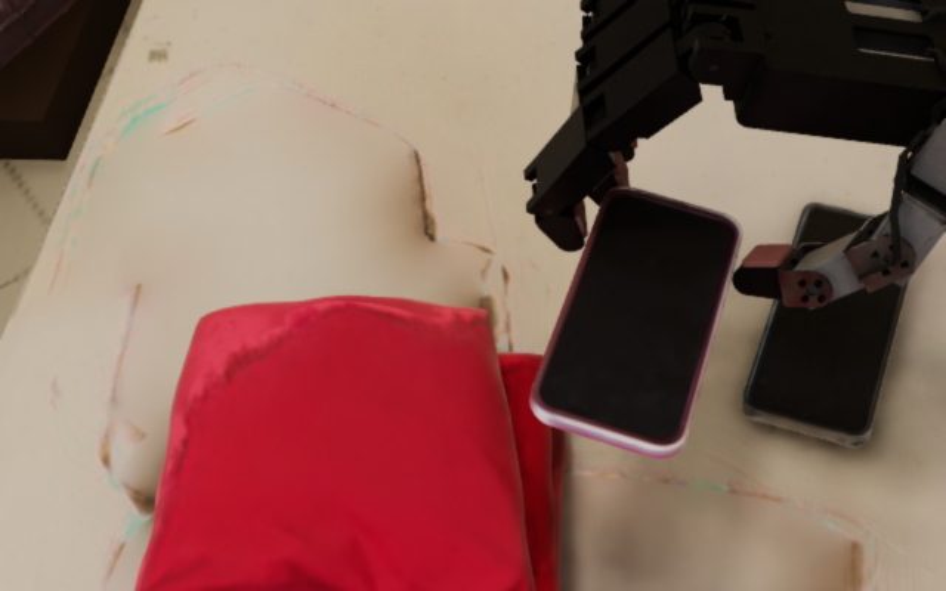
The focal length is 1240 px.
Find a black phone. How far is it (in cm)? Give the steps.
Pixel: (640, 331)
Opposite edges: (566, 298), (713, 343)
Apparent size = sqrt((713 - 566)^2 + (343 - 298)^2) = 154 px
Physical size: about 7.5 cm
Depth = focal length * physical size / apparent size = 1240 * 7.5 / 154 = 60.4 cm
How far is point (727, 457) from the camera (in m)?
0.779
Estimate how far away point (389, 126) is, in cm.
97.5
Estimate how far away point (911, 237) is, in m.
0.566
